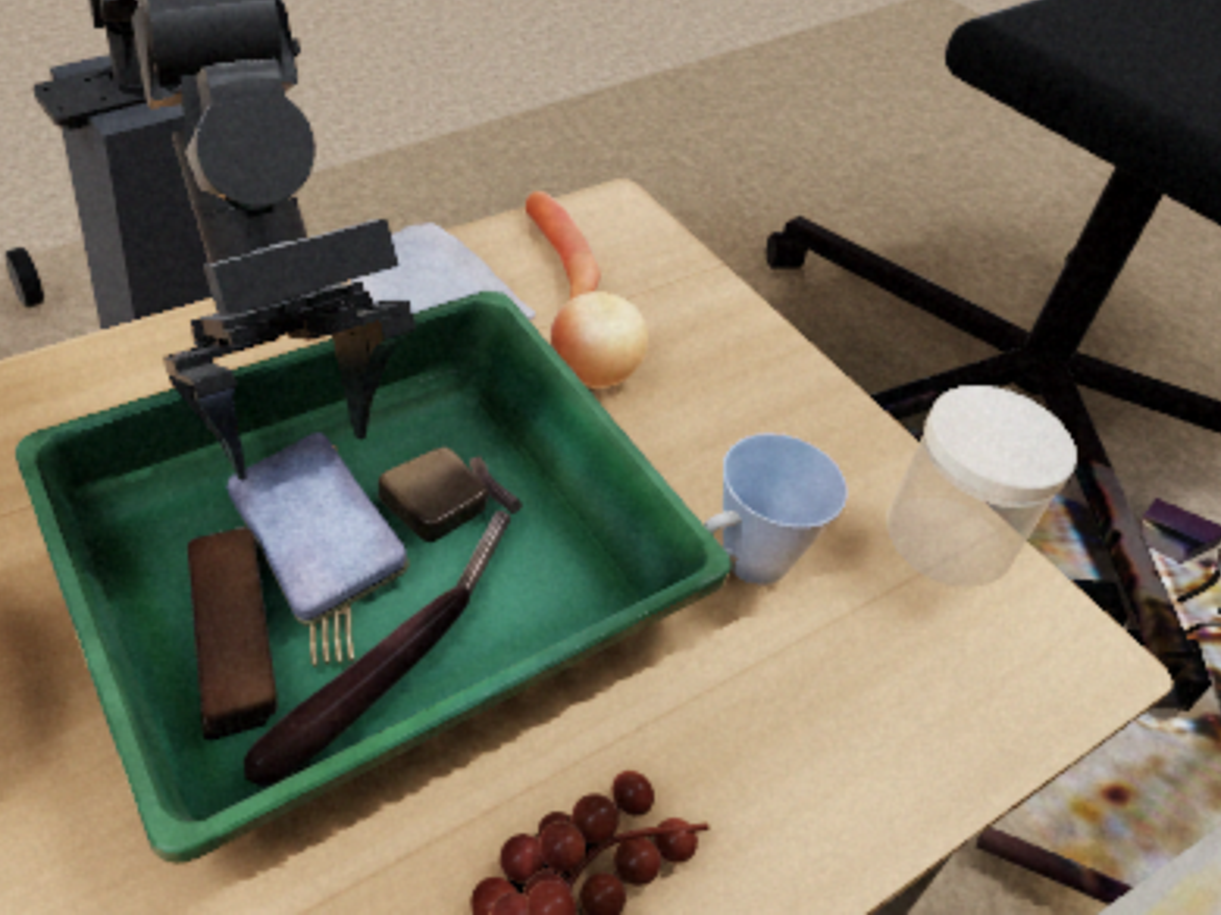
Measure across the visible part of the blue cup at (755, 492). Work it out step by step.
Real size ≈ 6.9 cm
Edge pixels: (723, 465), (813, 543)
Size in the image = √((813 − 723)² + (543 − 465)²) = 119 px
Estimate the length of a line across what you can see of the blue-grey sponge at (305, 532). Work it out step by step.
Real size ≈ 6.9 cm
Edge pixels: (266, 554), (367, 498)
Size in the image = √((367 − 266)² + (554 − 498)²) = 115 px
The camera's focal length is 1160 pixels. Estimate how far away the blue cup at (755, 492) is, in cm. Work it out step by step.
Distance from the camera = focal length × real size / size in the image = 1160 × 6.9 / 119 = 67.3 cm
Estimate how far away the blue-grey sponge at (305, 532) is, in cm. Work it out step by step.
Distance from the camera = focal length × real size / size in the image = 1160 × 6.9 / 115 = 69.6 cm
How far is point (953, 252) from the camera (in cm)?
179.1
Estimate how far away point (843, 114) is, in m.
2.08
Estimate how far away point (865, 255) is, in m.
1.59
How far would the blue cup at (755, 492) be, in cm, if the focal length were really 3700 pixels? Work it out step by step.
Distance from the camera = focal length × real size / size in the image = 3700 × 6.9 / 119 = 214.5 cm
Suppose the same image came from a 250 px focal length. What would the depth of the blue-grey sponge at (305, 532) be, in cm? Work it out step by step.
Distance from the camera = focal length × real size / size in the image = 250 × 6.9 / 115 = 15.0 cm
